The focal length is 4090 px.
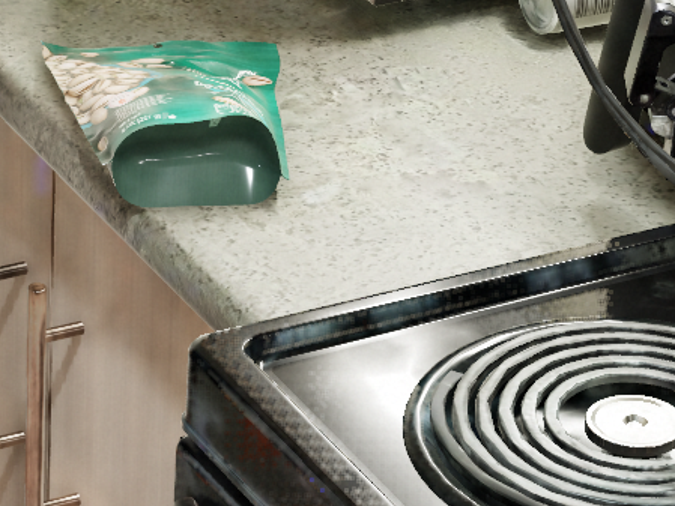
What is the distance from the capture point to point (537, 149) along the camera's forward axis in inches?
96.09

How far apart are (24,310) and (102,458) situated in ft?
0.41

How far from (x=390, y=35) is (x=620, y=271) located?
39.6 cm

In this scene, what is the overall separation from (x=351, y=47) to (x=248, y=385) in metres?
0.52

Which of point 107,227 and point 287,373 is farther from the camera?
point 107,227

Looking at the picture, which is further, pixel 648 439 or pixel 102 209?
pixel 102 209

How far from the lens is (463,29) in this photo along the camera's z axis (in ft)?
8.45

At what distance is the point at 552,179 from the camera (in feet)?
7.90

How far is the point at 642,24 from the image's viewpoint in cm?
214.6

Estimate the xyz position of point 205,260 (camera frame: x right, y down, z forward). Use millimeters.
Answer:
(-75, 4, 2308)

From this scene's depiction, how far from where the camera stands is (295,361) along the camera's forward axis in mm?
2117

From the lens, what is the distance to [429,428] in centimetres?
206.2

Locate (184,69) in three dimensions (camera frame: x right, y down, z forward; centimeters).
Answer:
(-9.2, -11.0, 245.5)

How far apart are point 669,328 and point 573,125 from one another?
1.145ft

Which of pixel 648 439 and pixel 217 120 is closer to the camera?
pixel 648 439

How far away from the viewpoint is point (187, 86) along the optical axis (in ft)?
7.85

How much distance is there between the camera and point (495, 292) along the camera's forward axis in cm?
217.9
